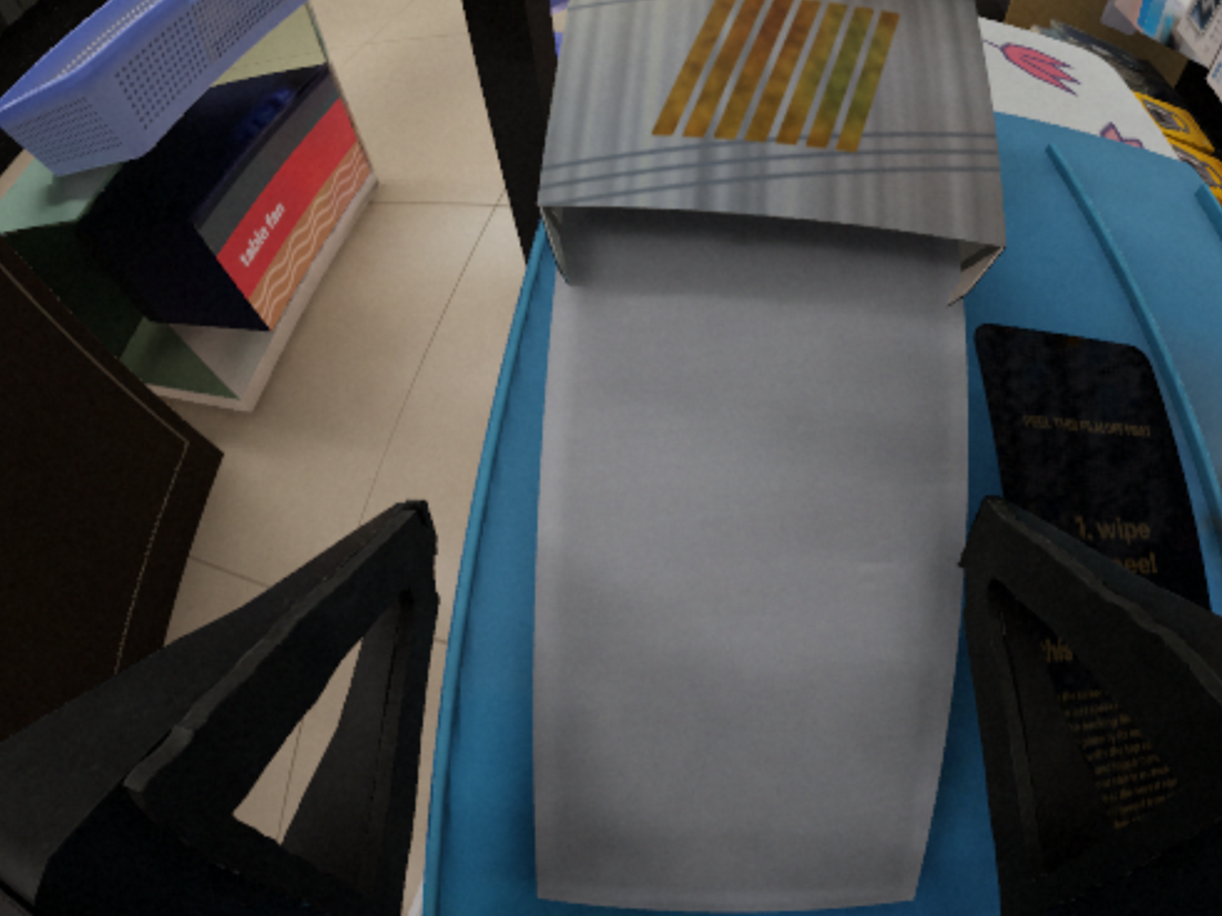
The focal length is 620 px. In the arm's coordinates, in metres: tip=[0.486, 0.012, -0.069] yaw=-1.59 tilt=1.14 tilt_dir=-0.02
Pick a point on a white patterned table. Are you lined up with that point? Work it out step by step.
White patterned table: pixel (1068, 70)
Where the gripper would land if lowered straight down: (702, 553)
Offset right in the picture ≈ 0.224 m
Offset up in the picture ≈ 0.277 m
Picture right, in the arm's axes = (cos(yaw), sin(yaw)) = (cos(-1.59), sin(-1.59)) = (-0.019, -1.000)
Picture up, in the arm's axes = (-sin(yaw), cos(yaw)) = (1.000, -0.019)
Move = offset right × picture right + offset up × picture up = 0.224 × (-0.019, -1.000) + 0.277 × (1.000, -0.019) = (0.273, -0.229) m
Target = tip + move = (0.486, 0.012) + (0.273, -0.229) = (0.759, -0.217) m
Length of the move = √(0.273² + (-0.229)²) = 0.356 m
Lined up (within 0.02 m)? 0.356 ≥ 0.02, so no
